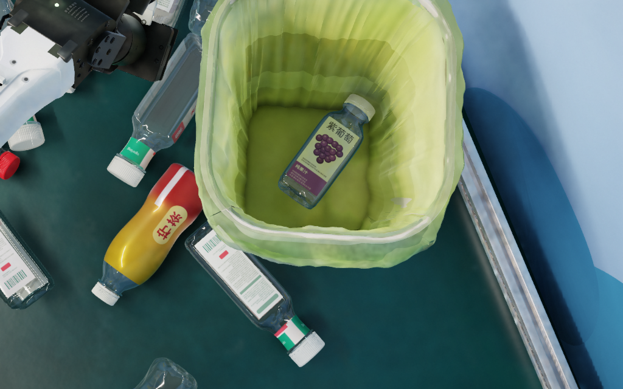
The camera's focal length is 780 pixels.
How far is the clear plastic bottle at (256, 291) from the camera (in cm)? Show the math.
Actual size ~ 18.3 cm
Edges: (199, 227), (302, 343)
Size in pixels = sqrt((302 - 199)**2 + (343 - 227)**2) = 155 px
Depth = focal length * actual size / size in pixels = 780 * 18.3 / 155 = 92.1 cm
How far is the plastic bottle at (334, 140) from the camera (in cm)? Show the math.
Actual size ~ 14.0 cm
Edges: (292, 199), (358, 107)
Size in pixels = sqrt((358 - 292)**2 + (199 - 107)**2) = 113 px
Depth = focal length * actual size / size in pixels = 780 * 14.0 / 113 = 96.6 cm
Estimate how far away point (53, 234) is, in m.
0.958
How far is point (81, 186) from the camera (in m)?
0.970
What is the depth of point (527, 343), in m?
0.909
